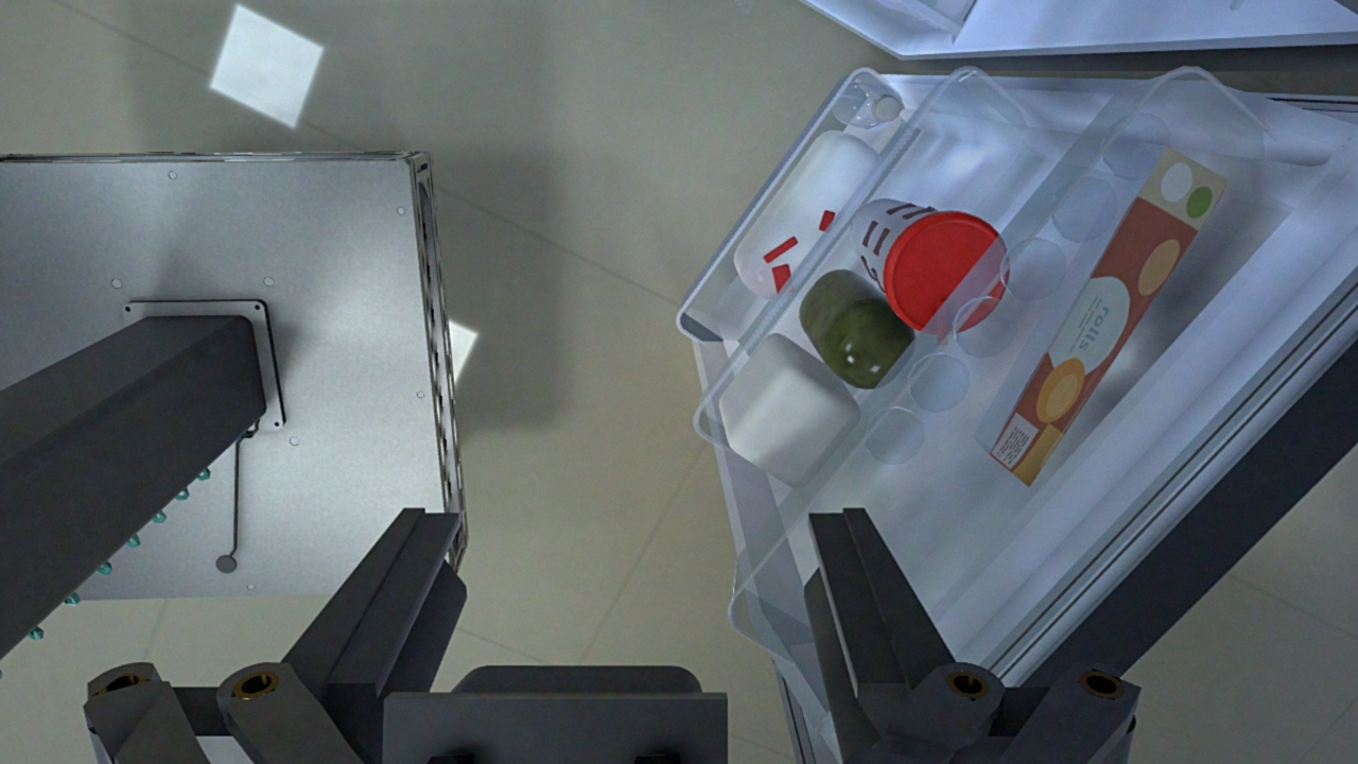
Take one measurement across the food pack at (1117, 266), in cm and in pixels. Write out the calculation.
True size ≈ 20.9 cm
Endpoints: (993, 457), (1189, 158)
Apparent size = √((1189 − 993)² + (457 − 158)²) = 358 px
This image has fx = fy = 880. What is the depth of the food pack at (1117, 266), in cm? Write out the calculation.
Depth = focal length × true size ÷ apparent size = 880 × 20.9 ÷ 358 = 51.4 cm
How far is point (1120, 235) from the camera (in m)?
0.52
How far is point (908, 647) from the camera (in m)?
0.14
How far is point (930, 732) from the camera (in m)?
0.12
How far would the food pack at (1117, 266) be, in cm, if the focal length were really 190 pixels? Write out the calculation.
Depth = focal length × true size ÷ apparent size = 190 × 20.9 ÷ 358 = 11.1 cm
